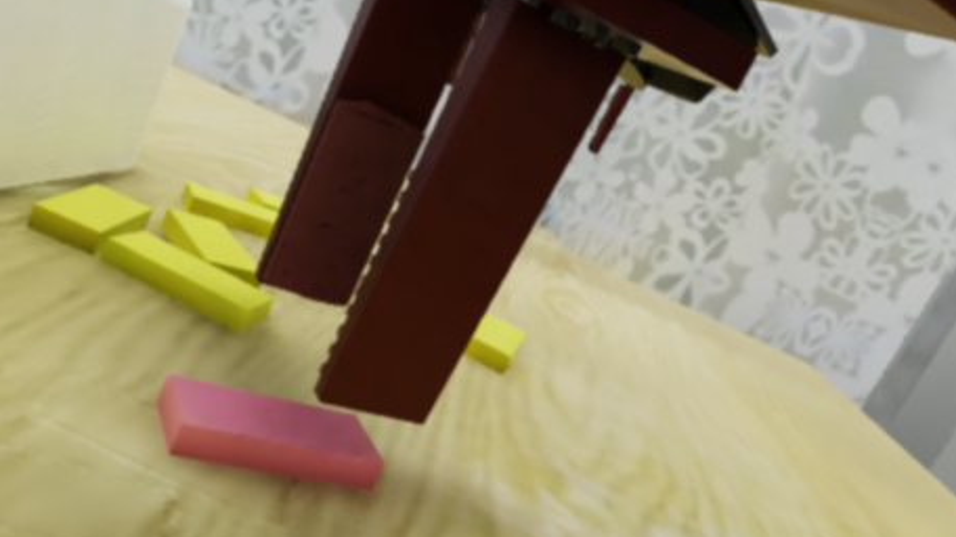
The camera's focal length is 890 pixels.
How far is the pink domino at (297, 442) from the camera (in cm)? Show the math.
Actual span: about 4.8 cm
Edges: (159, 412), (385, 462)
Span in the image = sqrt((385 - 159)^2 + (462 - 412)^2) = 231 px
Depth = focal length * actual span / span in the image = 890 * 4.8 / 231 = 18.5 cm
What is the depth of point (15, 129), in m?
0.256
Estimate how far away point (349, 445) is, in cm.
18.9
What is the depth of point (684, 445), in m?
0.327
